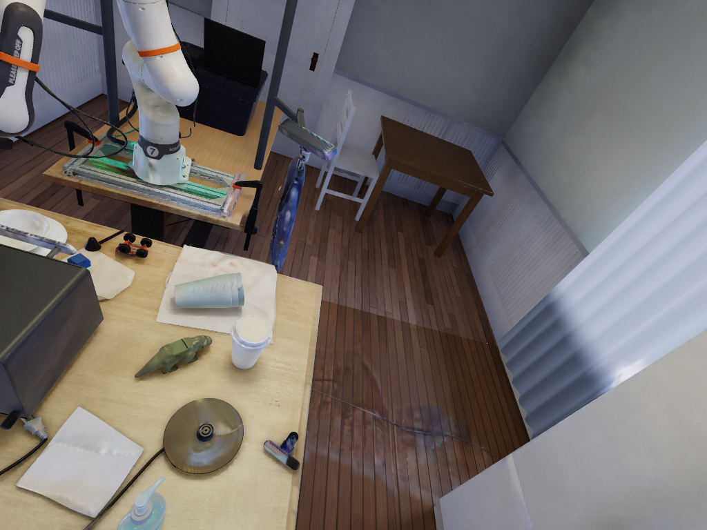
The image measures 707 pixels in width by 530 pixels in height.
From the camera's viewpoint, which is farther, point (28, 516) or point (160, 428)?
point (160, 428)

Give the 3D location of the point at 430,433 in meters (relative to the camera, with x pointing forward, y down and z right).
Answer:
(1.939, 0.895, 0.408)

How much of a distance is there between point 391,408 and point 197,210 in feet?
4.640

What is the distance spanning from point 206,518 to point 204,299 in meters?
0.452

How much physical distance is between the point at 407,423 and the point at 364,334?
1.900ft

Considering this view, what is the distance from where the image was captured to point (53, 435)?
642 millimetres

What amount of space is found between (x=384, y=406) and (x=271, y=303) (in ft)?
3.986

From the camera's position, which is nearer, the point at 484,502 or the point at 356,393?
the point at 484,502

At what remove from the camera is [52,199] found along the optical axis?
86.47 inches

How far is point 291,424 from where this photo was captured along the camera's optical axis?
0.805m

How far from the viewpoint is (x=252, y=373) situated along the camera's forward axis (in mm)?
858

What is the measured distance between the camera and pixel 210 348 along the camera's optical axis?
34.08 inches

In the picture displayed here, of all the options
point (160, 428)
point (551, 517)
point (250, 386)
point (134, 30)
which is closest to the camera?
point (160, 428)

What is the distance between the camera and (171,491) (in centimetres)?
64.4

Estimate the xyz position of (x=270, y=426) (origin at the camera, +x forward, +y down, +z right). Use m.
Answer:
(0.785, 0.347, -0.179)

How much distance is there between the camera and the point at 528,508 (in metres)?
1.175

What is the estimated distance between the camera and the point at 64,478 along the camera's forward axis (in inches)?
23.62
